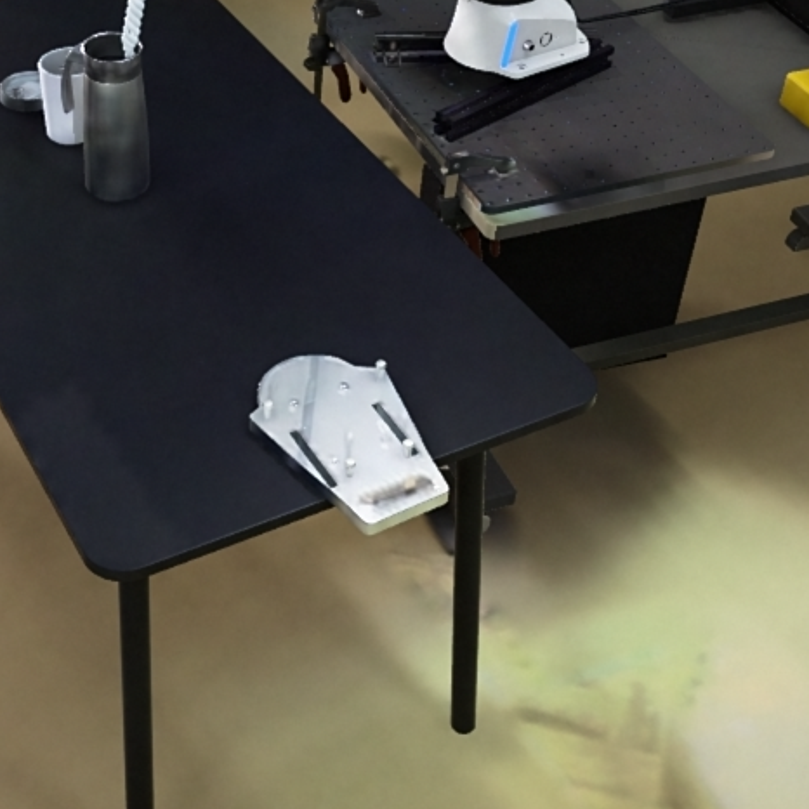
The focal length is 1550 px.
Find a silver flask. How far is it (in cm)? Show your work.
Position in the image: (118, 92)
Opposite edges: (98, 35), (111, 201)
Size in pixels = √((111 − 98)² + (201 − 35)²) = 167 px
Real size ≈ 23.9 cm
Depth = focal length × real size / size in pixels = 1550 × 23.9 / 167 = 221.8 cm
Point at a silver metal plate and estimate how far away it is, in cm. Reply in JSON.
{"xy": [356, 412], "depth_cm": 186.7}
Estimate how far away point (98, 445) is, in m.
1.841
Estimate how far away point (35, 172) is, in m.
2.291
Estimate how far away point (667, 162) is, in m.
2.278
